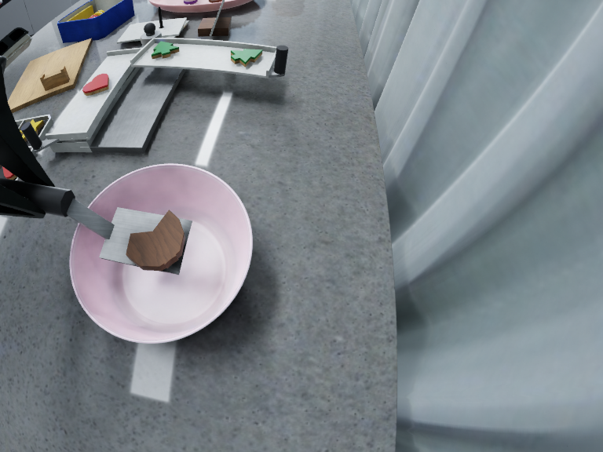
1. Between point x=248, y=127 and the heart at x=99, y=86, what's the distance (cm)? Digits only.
18.4
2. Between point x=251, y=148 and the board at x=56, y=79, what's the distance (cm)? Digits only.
31.5
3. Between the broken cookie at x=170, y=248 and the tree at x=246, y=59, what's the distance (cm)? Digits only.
23.0
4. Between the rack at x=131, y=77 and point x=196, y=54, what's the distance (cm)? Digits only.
9.1
